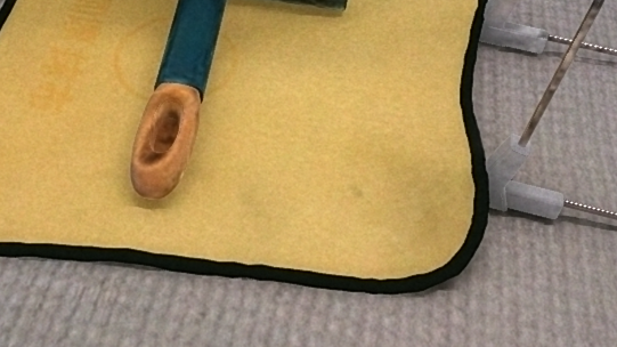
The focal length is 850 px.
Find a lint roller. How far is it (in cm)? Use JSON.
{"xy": [179, 90], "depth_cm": 44.5}
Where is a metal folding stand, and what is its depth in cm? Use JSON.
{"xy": [516, 152], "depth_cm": 40.3}
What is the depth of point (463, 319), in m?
0.39
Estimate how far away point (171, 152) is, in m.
0.42
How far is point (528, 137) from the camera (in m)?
0.40
